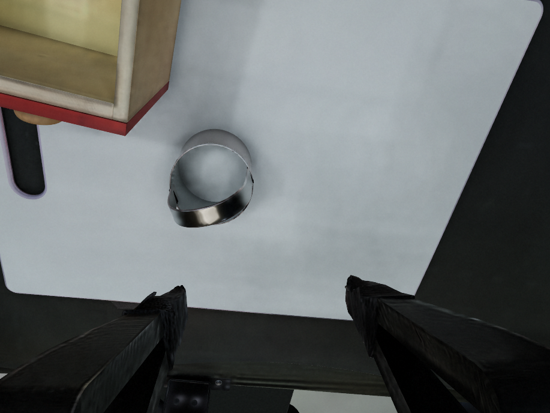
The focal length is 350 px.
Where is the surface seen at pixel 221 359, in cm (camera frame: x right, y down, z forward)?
(-5.5, 15.7, 36.3)

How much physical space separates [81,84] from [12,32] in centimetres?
8.9

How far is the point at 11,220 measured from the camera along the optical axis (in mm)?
267

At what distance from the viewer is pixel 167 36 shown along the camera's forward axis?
19.1 centimetres

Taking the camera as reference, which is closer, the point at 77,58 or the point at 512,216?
the point at 77,58

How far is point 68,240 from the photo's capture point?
0.915 ft

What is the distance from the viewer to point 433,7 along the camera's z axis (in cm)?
22.1

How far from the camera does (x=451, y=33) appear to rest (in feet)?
0.751

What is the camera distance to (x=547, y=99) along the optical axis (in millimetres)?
260

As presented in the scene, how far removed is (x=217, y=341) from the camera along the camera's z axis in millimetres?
351

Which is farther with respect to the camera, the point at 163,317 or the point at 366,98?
the point at 366,98

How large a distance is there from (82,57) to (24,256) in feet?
0.596

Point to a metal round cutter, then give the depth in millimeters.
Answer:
(212, 212), 193 millimeters

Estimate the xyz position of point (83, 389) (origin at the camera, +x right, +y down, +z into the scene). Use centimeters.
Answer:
(-3.7, 3.5, 6.7)

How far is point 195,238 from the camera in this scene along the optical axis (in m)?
0.287

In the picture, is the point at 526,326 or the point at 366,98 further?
the point at 526,326

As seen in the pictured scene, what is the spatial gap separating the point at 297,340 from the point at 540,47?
30.8 centimetres

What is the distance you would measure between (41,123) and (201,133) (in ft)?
0.305
